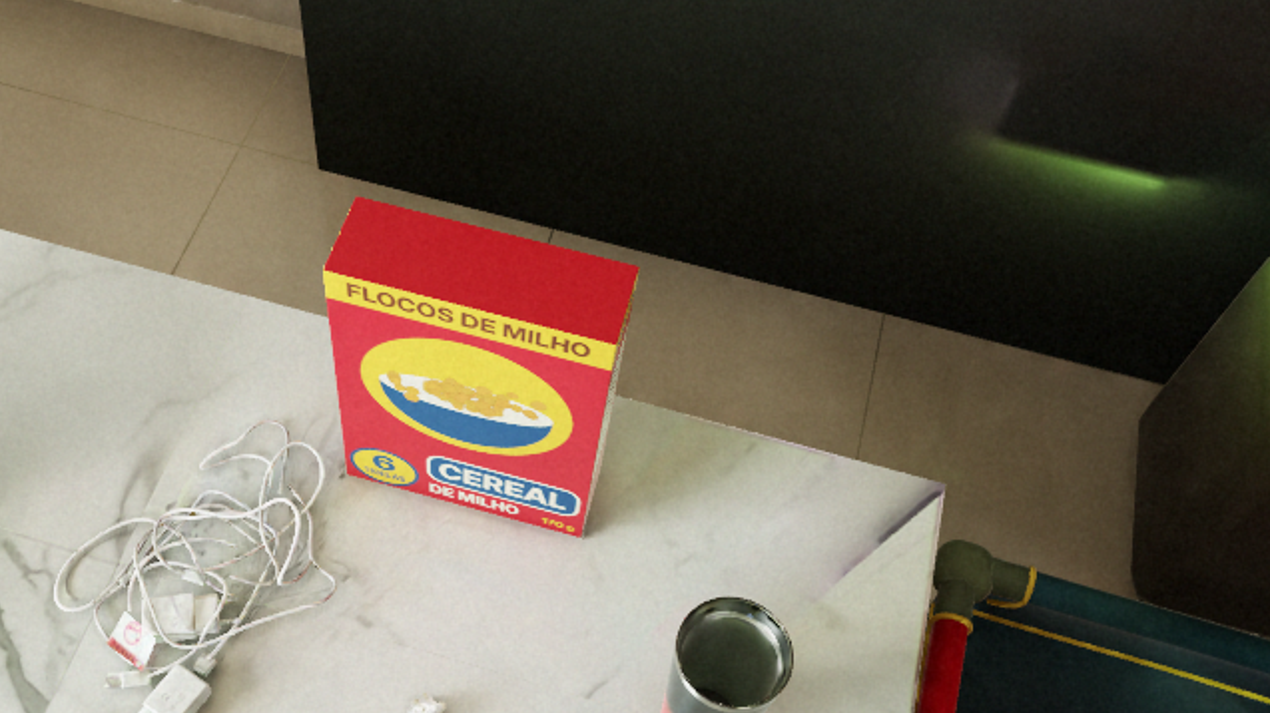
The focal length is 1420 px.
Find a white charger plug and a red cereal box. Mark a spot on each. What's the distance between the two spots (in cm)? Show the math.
White charger plug: pixel (174, 700), depth ≈ 112.5 cm
Red cereal box: pixel (413, 321), depth ≈ 102.9 cm
Offset across the image ≈ 35.7 cm
Depth offset = 112.5 - 102.9 = 9.6 cm
Distance = sqrt(offset across the image^2 + depth offset^2) = sqrt(35.7^2 + 9.6^2) = 37.0 cm
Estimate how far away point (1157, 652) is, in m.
1.472
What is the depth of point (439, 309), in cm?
100.7
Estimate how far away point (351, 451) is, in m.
1.222
